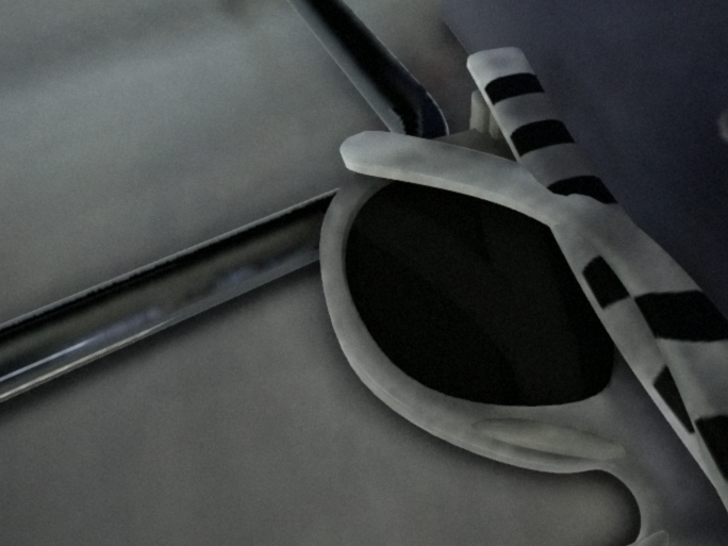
the white sunglasses @ (645, 382) depth estimate ... 41 millimeters
viewer distance to the spot at pixel (4, 439) ... 75 millimeters
the spot at pixel (539, 218) z-depth ... 55 millimeters
the spot at pixel (393, 481) depth estimate ... 63 millimeters
more distant of the spot at pixel (71, 213) / the spot at pixel (113, 112) ... the spot at pixel (113, 112)
